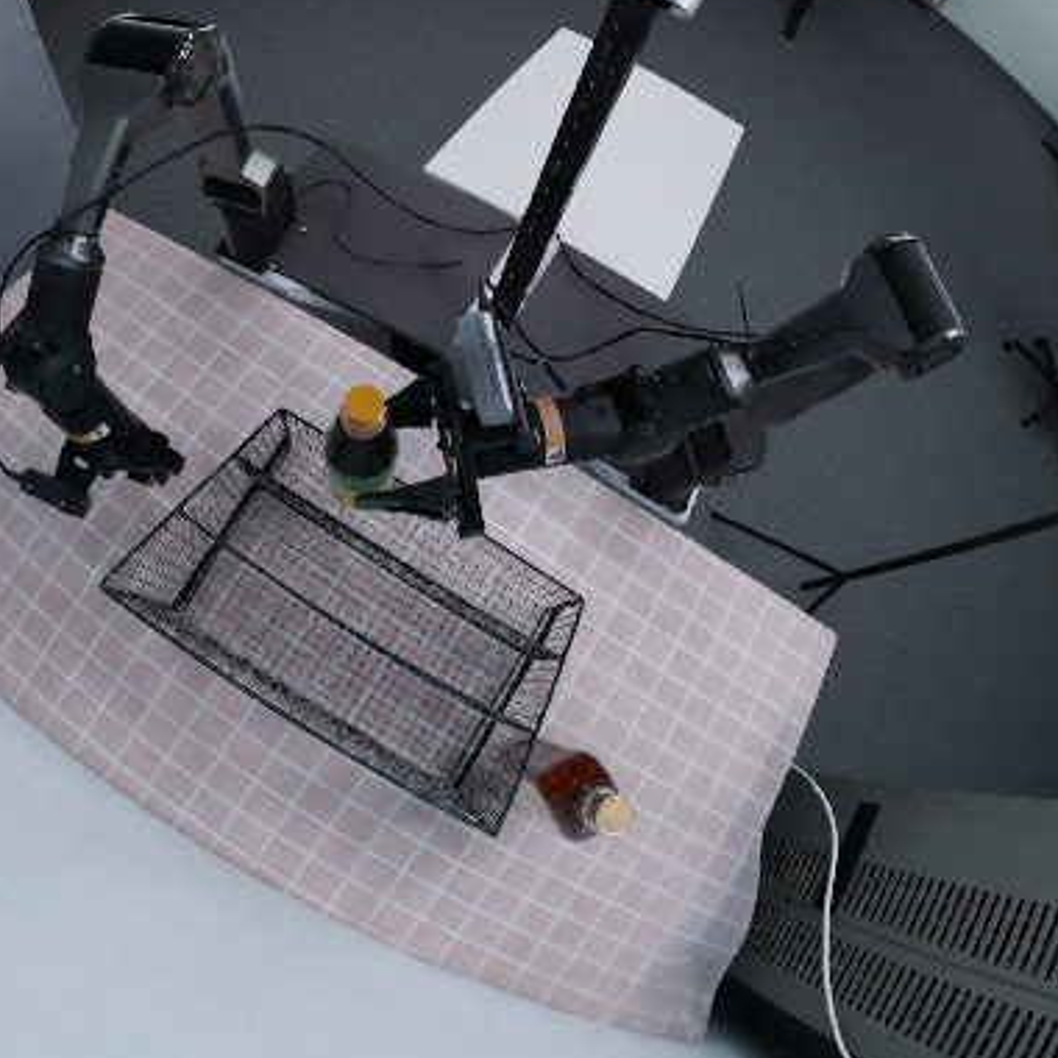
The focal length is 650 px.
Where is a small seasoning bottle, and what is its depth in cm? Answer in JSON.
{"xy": [357, 430], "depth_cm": 40.9}
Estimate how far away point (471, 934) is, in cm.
62.0
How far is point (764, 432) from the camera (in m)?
0.598
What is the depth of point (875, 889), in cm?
59.0
